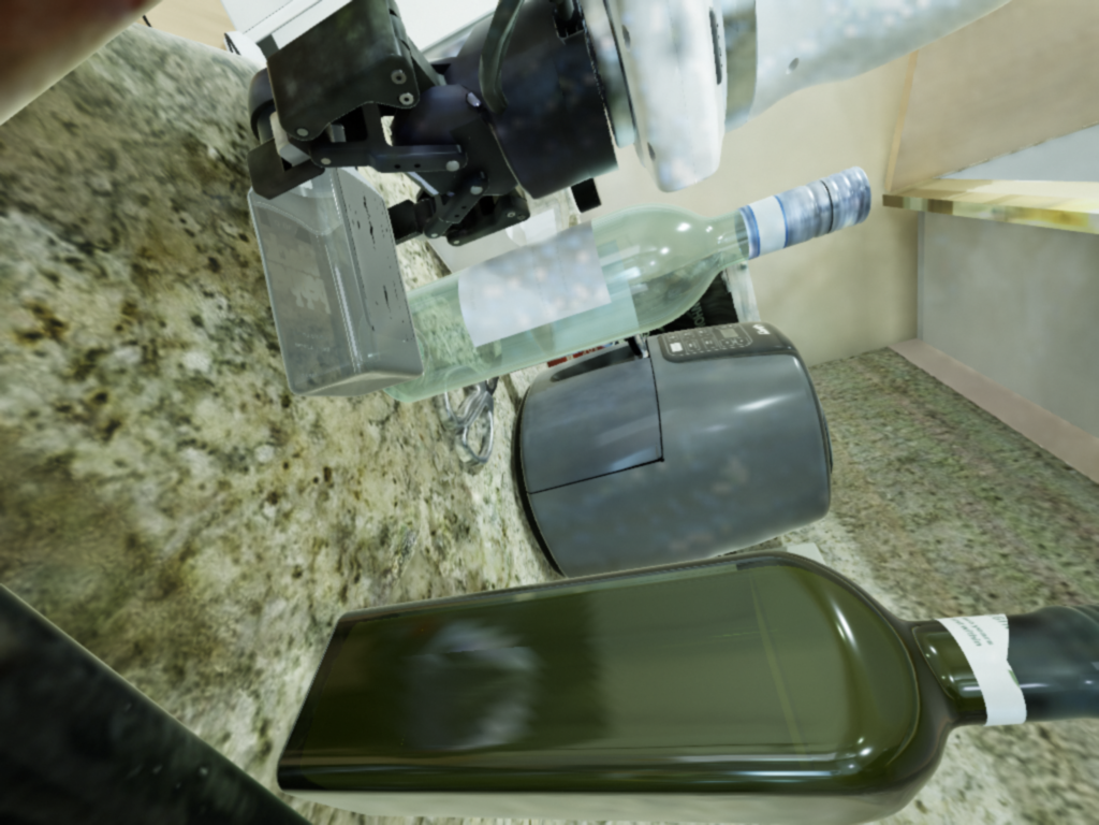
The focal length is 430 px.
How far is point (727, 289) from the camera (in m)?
0.661
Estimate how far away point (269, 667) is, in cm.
18.2
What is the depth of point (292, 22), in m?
1.469
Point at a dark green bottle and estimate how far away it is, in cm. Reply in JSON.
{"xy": [818, 659], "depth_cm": 13.1}
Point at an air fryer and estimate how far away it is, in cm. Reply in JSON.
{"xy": [722, 502], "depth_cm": 43.3}
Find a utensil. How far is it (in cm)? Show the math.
Pixel: (466, 416)
Opposite edges: (468, 395), (488, 461)
Size in the image = sqrt((488 - 468)^2 + (461 - 395)^2) = 69 px
True size ≈ 6.4 cm
Distance from the camera = focal length * true size / size in the image = 430 * 6.4 / 69 = 39.9 cm
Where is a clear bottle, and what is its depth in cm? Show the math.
Pixel: (488, 335)
Opposite edges: (583, 222), (622, 339)
Size in the image = sqrt((622 - 583)^2 + (339 - 222)^2) = 123 px
True size ≈ 7.2 cm
Distance from the camera = focal length * true size / size in the image = 430 * 7.2 / 123 = 25.2 cm
